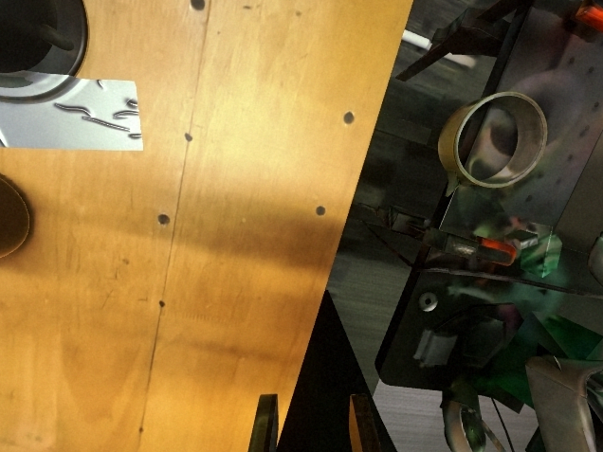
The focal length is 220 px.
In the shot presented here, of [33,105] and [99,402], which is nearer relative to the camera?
[33,105]

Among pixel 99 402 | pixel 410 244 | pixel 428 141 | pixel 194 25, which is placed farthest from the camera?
pixel 410 244

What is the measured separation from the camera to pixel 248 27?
0.524ft

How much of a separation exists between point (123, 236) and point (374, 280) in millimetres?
1199

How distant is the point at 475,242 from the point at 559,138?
6.40 inches

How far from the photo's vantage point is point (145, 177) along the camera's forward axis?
0.586 ft

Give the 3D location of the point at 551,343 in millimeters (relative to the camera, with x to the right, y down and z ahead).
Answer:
(264, 123, 228)

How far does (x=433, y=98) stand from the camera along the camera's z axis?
1.004 m

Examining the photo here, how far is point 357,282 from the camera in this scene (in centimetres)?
120.6

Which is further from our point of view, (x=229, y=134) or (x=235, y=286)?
(x=235, y=286)

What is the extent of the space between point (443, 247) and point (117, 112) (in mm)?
279

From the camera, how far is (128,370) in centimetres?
22.0

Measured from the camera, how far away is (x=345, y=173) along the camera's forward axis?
192 millimetres

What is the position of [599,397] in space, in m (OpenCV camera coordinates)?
(0.248, 0.142, 0.180)

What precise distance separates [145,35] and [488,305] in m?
0.417

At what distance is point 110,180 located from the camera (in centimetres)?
17.7

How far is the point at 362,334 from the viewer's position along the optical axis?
4.236 ft
